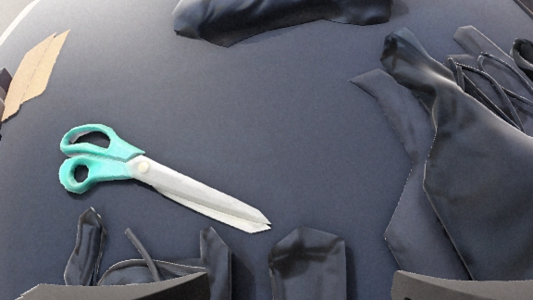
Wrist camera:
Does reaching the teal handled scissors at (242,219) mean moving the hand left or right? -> Left, as far as I can tell.
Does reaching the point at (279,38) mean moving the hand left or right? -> Left, as far as I can tell.
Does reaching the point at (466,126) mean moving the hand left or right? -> Right, as far as I can tell.
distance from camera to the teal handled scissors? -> 0.158 meters or so.
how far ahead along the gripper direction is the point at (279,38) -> 0.169 meters in the pointing direction.
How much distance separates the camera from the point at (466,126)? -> The camera is 0.150 meters from the point at (466,126).
